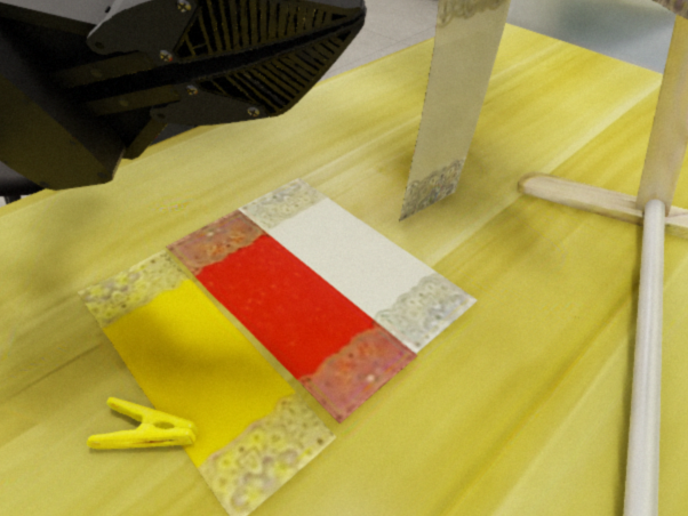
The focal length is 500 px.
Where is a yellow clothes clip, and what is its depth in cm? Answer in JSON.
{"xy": [161, 426], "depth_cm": 29.3}
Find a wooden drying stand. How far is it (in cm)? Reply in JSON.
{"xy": [672, 105], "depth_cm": 37.7}
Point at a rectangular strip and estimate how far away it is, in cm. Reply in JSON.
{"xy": [472, 57], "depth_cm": 34.7}
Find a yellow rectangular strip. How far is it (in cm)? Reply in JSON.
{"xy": [261, 406], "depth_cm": 30.6}
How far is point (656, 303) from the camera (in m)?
0.345
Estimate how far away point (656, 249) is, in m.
0.384
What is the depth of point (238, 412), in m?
0.303
